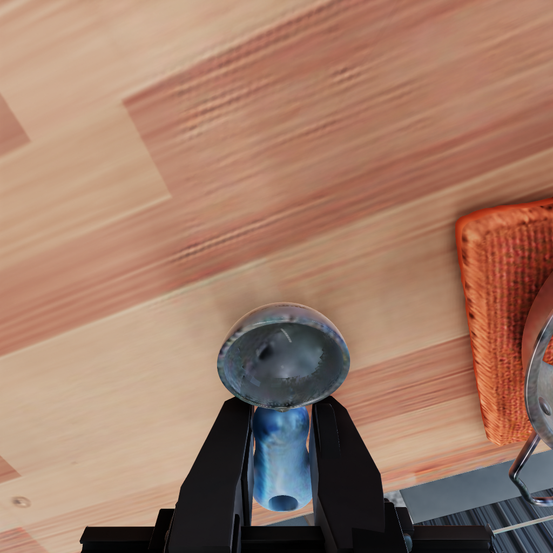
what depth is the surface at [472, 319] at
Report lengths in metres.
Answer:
0.125 metres
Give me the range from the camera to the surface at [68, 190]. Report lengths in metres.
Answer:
0.115 metres
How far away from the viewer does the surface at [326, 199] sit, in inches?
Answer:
4.6 inches
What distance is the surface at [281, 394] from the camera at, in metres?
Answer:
0.113 metres
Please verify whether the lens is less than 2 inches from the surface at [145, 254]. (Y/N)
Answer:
N
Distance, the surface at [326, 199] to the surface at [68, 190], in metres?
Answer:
0.083 metres
